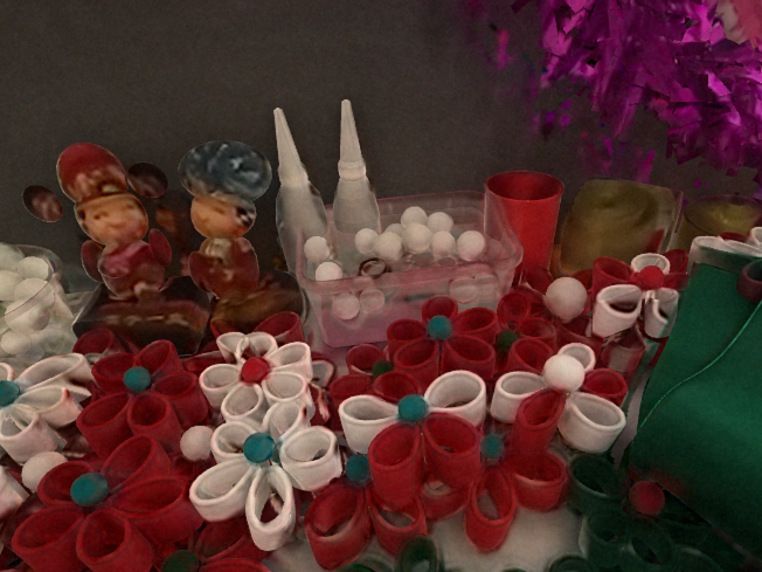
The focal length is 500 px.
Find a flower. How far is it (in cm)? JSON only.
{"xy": [375, 417], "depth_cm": 17.2}
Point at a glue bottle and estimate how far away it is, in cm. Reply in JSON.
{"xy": [312, 216], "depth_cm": 25.0}
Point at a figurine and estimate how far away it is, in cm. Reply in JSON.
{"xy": [124, 259], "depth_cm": 22.7}
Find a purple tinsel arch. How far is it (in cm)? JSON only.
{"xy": [644, 67], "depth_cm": 22.0}
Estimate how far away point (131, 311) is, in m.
0.231
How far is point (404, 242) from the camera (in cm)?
23.8
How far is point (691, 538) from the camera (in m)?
0.148
